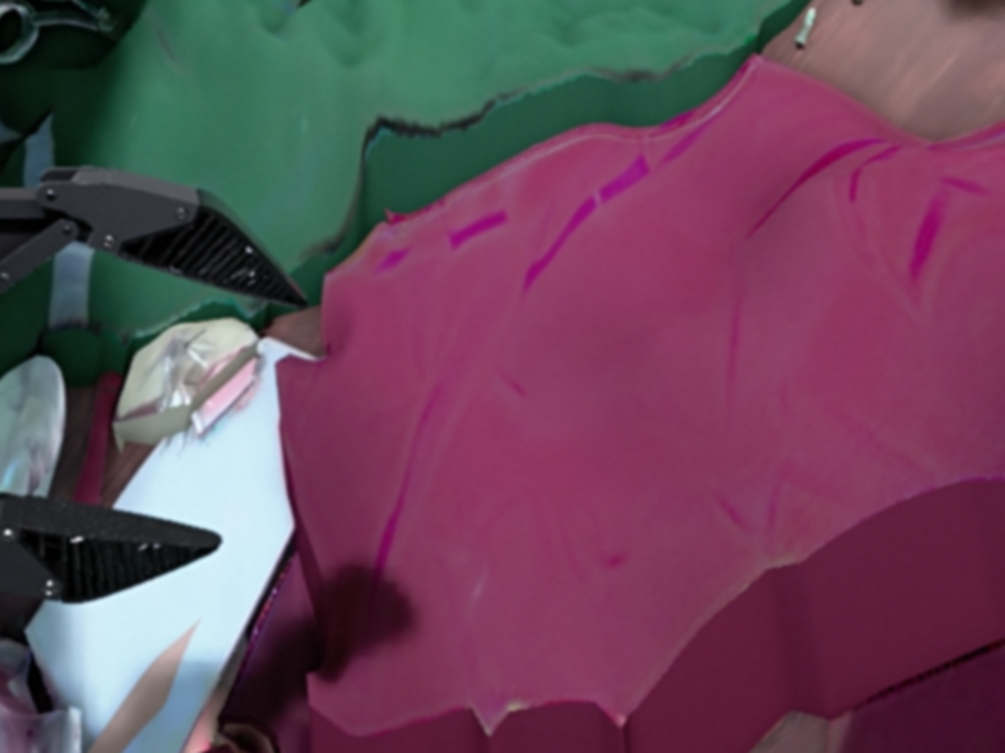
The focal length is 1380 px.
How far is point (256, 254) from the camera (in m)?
0.487
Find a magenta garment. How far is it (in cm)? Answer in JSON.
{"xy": [824, 464], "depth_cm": 67.3}
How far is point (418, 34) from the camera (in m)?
0.740
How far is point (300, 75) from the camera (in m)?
0.750
